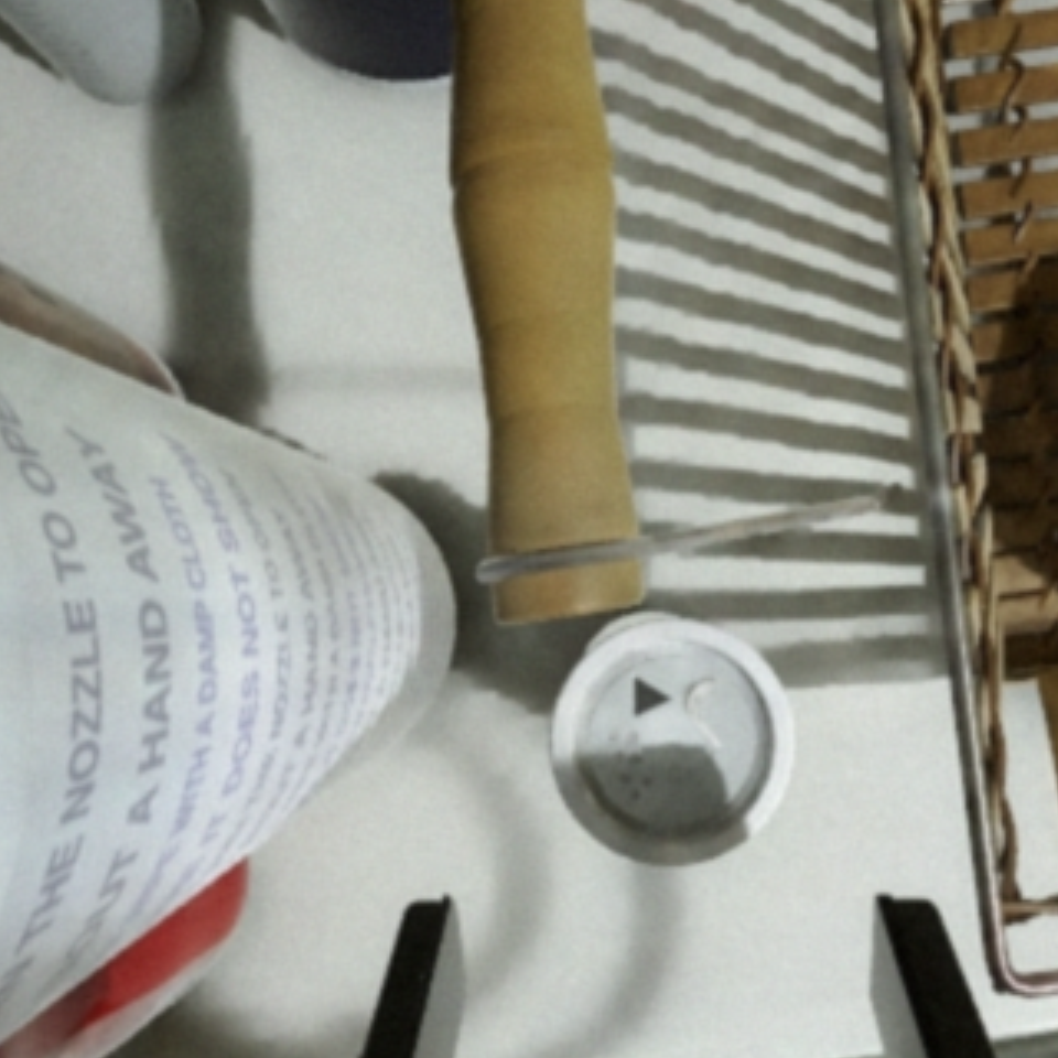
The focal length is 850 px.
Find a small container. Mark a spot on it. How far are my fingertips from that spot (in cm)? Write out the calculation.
Where the fingertips would meet: at (660, 922), depth ≈ 12.1 cm
Small container: at (656, 692), depth ≈ 14.5 cm
Forward = object depth - fingertip depth = 14.5 - 12.1 = 2.4 cm
Right of the fingertips ≈ 0.0 cm
Down from the fingertips ≈ -3.0 cm
Distance = sqrt(forward^2 + right^2 + down^2) = sqrt(2.4^2 + 0.0^2 + (-3.0)^2) = 3.8 cm
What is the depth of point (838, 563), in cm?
23.2
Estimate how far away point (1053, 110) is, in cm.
23.1
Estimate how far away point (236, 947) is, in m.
0.23
